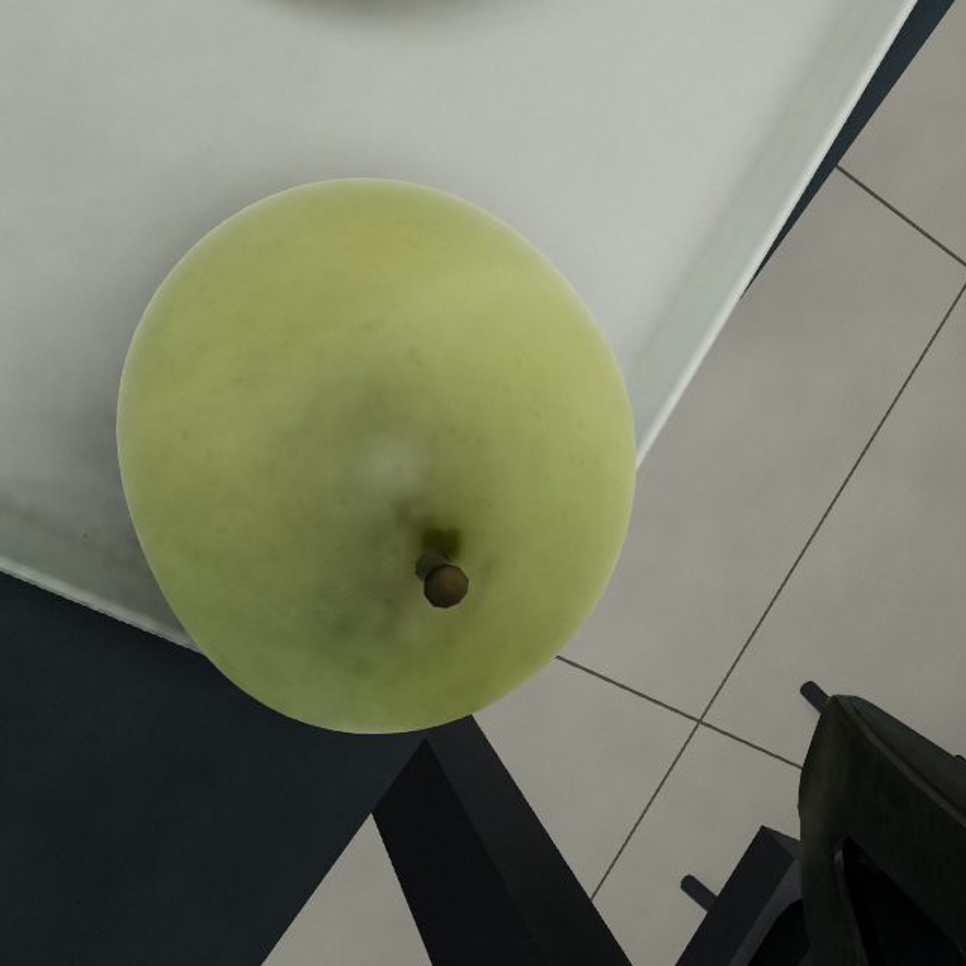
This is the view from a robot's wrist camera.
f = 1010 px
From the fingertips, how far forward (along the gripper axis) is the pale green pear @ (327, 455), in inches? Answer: Around 1.0 inches
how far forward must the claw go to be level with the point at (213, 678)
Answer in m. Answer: Around 0.081 meters
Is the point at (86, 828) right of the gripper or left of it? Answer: Left
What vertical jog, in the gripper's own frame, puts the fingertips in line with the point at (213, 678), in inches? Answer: Down by 2.7 inches
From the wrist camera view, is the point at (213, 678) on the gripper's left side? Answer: Yes
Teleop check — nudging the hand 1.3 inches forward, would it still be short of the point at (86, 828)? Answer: Yes
